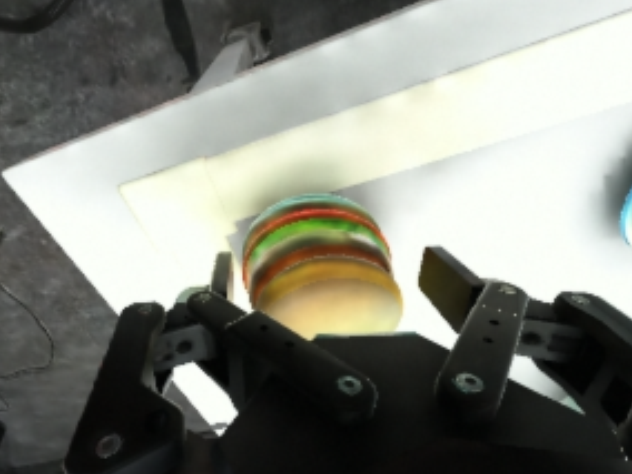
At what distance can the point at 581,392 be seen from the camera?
0.383ft

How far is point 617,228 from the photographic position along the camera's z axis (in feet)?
0.751

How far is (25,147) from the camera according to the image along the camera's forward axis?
82.8cm

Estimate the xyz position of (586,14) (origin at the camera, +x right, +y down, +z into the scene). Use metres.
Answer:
(0.097, -0.083, 0.163)

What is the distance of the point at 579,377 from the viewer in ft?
0.408

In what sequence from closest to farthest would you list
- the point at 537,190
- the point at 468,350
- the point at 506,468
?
the point at 506,468, the point at 468,350, the point at 537,190

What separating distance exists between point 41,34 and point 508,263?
1.016 m

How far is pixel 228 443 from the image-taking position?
6.5 cm

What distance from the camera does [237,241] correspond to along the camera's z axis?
19.0 cm

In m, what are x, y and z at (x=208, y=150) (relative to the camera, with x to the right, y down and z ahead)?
(-0.055, -0.040, 0.160)

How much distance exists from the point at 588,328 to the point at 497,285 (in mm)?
25

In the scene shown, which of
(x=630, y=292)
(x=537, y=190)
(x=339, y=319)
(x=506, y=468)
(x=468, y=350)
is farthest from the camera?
(x=630, y=292)

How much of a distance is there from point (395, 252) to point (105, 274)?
0.173 m

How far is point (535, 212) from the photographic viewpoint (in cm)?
21.3

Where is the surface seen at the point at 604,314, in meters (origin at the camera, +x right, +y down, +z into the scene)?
(0.080, 0.024, 0.118)

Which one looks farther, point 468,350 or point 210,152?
point 210,152

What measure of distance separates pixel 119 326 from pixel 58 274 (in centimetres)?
130.3

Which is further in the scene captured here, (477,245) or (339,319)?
(477,245)

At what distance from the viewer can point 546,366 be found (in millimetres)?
127

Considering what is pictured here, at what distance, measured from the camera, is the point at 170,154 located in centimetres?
15.7

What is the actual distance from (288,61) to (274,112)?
0.020 meters

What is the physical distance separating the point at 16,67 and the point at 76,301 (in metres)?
0.785

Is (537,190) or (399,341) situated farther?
(537,190)
